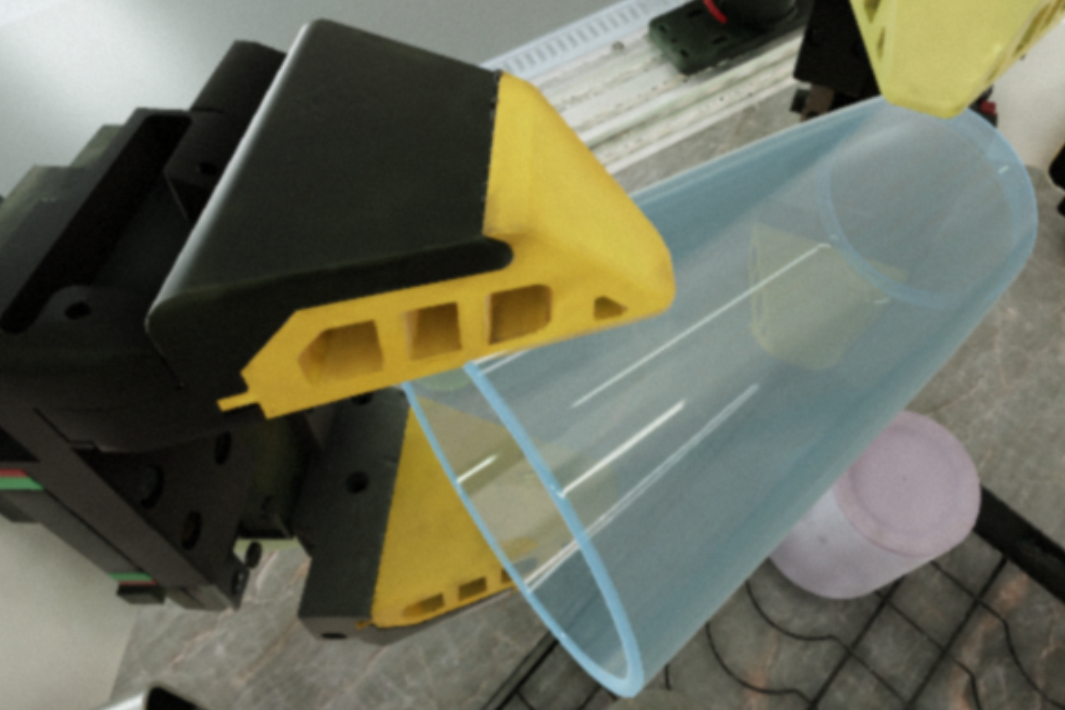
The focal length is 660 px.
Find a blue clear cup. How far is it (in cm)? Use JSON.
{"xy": [631, 499], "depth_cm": 9.1}
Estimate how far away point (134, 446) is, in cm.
7.9
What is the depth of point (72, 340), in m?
0.068
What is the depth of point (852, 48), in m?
0.212
